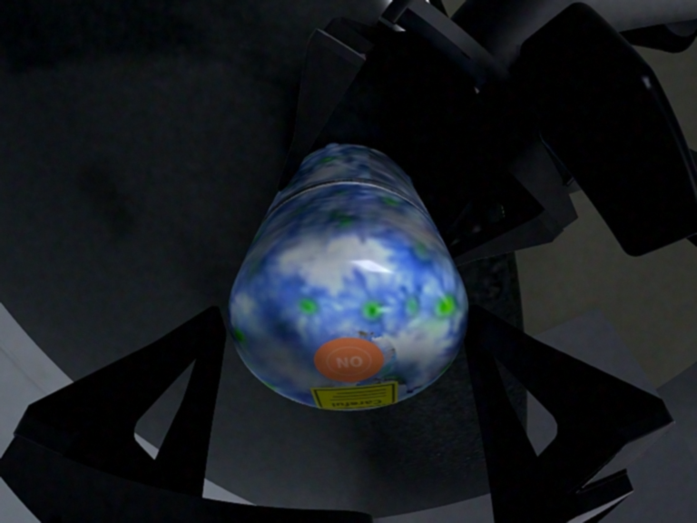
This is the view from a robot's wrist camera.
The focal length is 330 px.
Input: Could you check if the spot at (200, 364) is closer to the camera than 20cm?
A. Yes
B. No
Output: A
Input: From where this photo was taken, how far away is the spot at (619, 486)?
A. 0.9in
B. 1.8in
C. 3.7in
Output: B
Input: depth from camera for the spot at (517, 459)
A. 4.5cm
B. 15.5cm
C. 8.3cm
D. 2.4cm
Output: C
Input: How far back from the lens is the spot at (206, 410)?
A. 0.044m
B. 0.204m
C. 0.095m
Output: C
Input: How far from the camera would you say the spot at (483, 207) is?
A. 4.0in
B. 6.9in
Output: B
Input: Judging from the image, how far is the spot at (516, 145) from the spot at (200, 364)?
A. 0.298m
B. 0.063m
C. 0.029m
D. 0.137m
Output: D
